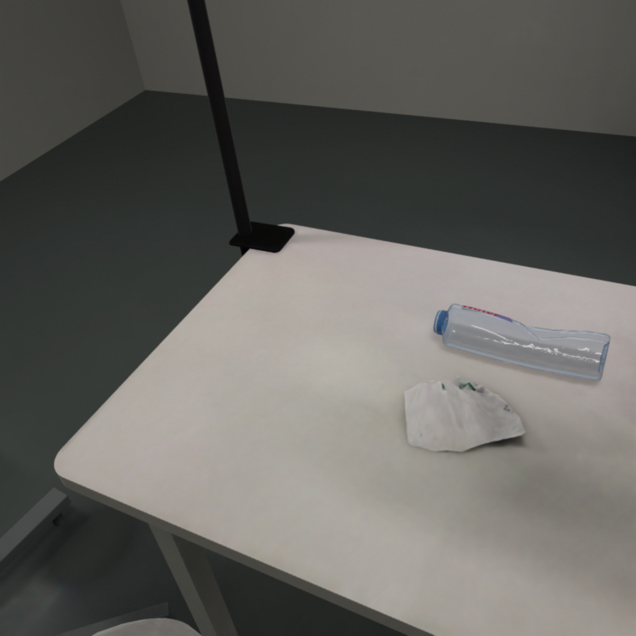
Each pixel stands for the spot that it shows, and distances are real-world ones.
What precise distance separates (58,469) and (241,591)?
78.8 cm

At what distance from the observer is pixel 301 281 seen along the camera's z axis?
3.486 feet

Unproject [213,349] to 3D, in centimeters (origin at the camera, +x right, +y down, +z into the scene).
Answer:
(-15.0, 4.5, 96.1)

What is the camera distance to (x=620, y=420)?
0.784 meters

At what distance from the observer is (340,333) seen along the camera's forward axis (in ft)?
3.142

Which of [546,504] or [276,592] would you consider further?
[276,592]

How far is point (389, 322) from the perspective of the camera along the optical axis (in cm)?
96.4

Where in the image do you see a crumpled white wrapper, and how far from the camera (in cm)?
(441,420), 78.4 cm

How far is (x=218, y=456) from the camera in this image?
809 mm

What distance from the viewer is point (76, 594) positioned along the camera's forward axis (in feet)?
4.962

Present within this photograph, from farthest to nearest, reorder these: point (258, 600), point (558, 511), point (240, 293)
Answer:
point (258, 600), point (240, 293), point (558, 511)

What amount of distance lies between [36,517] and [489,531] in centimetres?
125.7

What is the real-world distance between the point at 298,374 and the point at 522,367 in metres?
0.293

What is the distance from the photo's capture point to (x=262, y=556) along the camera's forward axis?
2.299ft

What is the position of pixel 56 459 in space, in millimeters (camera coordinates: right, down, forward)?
(-327, 176, 834)

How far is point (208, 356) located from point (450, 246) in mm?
1599

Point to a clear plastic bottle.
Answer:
(461, 323)

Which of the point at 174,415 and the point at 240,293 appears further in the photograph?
the point at 240,293

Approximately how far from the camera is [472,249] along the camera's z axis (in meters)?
2.358
